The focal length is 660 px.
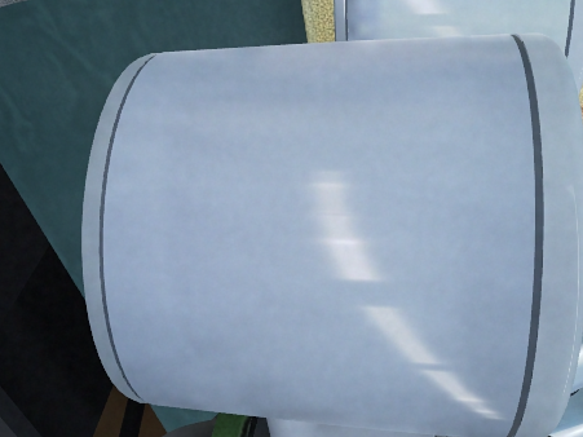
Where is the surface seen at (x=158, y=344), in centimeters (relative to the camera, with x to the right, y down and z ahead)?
(-1.6, 1.5, 8.3)

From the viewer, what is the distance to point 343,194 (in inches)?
2.94

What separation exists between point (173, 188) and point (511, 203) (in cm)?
3.9

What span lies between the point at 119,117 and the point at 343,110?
1.11 inches

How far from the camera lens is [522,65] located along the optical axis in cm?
7.9

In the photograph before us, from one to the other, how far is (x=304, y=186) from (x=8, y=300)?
44.3 cm

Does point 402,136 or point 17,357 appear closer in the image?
point 402,136

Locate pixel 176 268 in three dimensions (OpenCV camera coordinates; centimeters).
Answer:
(-1.3, 0.6, 7.9)

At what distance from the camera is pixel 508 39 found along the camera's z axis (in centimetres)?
8.6

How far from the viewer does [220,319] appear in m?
0.079

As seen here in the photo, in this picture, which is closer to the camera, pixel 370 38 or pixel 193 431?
pixel 193 431

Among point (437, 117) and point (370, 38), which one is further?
point (370, 38)

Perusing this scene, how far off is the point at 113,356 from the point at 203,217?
2.3cm

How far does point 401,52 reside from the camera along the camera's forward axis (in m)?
0.085

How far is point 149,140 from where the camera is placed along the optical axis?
82mm

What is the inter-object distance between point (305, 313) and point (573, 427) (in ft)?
0.757

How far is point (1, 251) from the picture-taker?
0.522 meters

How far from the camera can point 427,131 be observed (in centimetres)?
7.5

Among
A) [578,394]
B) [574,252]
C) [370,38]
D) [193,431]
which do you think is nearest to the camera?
[574,252]

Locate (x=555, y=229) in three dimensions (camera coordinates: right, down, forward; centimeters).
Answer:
(2.8, 0.1, 7.0)

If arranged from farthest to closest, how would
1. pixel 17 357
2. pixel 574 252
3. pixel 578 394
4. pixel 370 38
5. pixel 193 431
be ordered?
pixel 17 357 → pixel 578 394 → pixel 370 38 → pixel 193 431 → pixel 574 252

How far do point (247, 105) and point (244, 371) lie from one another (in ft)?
0.107

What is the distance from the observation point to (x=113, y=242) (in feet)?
0.263
